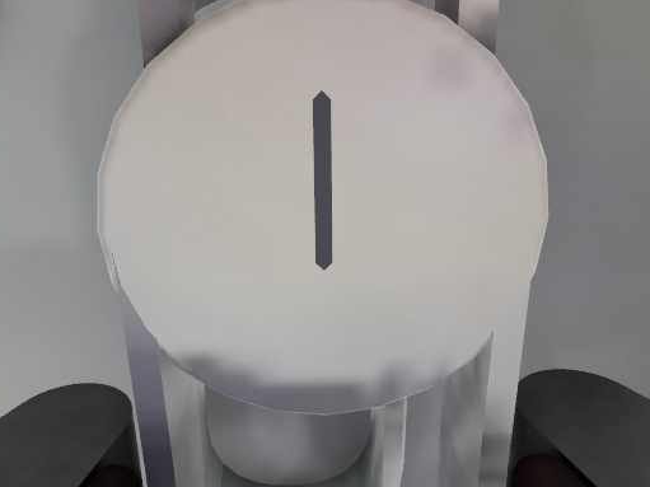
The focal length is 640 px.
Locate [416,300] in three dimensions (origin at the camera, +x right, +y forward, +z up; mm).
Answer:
(13, 90, -8)

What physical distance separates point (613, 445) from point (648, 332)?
92mm

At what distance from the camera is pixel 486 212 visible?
0.086 m

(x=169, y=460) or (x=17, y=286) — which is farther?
(x=17, y=286)

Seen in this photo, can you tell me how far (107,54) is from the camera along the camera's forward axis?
14.4 centimetres

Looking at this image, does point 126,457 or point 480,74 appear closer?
point 480,74

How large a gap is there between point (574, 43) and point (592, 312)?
71 millimetres

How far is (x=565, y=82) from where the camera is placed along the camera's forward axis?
152 millimetres

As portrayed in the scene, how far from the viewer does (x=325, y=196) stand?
0.083 m

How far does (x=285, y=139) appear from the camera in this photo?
8.1 centimetres

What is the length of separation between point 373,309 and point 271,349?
15 mm

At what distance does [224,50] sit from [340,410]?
5.3cm

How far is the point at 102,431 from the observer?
0.101m

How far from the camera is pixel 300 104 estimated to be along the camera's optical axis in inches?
3.12

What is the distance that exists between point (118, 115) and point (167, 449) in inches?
1.97

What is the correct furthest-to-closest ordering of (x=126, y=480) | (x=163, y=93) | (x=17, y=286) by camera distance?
(x=17, y=286) → (x=126, y=480) → (x=163, y=93)

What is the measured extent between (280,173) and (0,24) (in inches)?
3.83

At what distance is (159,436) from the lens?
0.095 m

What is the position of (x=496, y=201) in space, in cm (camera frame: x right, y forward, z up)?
(2.2, 8.5, 0.6)

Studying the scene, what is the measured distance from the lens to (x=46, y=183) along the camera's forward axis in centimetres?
15.4

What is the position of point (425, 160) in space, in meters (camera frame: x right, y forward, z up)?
(0.013, 0.083, 0.011)

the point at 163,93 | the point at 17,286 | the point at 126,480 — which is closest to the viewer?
the point at 163,93

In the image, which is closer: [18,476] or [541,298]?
[18,476]
